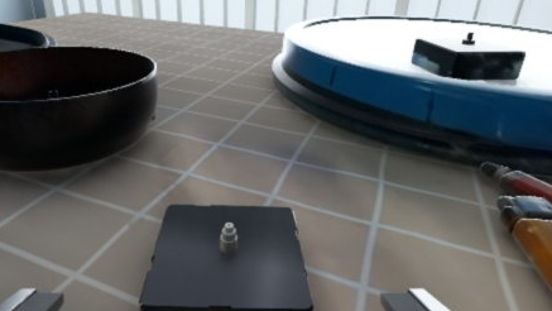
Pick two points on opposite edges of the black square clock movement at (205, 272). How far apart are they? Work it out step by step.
True span ≈ 5.5 cm
Edge pixels: (148, 271), (306, 275)
Apparent span = √((306 - 148)² + (275 - 271)²) = 158 px
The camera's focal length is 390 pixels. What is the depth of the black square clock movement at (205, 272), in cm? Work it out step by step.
Depth = focal length × true span / apparent span = 390 × 5.5 / 158 = 13.6 cm
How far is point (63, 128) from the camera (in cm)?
20.2
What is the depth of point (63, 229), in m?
0.178
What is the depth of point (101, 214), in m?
0.189
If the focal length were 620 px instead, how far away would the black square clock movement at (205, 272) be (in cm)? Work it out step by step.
Depth = focal length × true span / apparent span = 620 × 5.5 / 158 = 21.6 cm
